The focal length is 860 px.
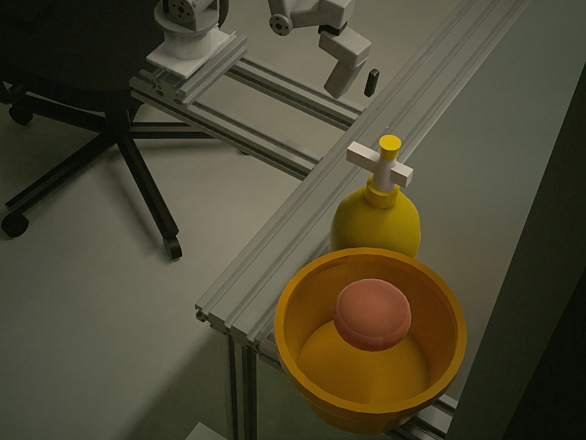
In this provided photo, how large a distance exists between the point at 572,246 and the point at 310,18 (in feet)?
2.155

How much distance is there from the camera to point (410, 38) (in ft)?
8.058

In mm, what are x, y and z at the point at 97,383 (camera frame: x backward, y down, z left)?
(-1727, 329, 392)

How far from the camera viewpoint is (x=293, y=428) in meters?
1.678

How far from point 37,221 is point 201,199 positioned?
0.381m

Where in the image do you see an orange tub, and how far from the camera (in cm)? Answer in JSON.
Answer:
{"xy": [397, 349], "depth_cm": 90.9}

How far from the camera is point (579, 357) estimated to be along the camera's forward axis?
1.521ft

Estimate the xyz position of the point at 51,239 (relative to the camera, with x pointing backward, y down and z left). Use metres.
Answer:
(-1.956, 0.044, 0.550)

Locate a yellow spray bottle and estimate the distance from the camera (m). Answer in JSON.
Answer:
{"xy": [382, 205], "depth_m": 0.872}

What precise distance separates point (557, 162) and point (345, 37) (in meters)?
0.665

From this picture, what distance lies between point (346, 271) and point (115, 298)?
1.071m

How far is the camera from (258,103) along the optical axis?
2.264m

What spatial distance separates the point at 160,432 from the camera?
1664mm

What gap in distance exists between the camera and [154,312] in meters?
1.839

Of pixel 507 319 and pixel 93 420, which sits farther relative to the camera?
pixel 93 420

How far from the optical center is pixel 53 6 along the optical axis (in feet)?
4.586

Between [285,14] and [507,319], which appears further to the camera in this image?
[285,14]

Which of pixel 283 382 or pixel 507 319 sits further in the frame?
pixel 283 382

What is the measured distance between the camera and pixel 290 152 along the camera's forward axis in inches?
43.24
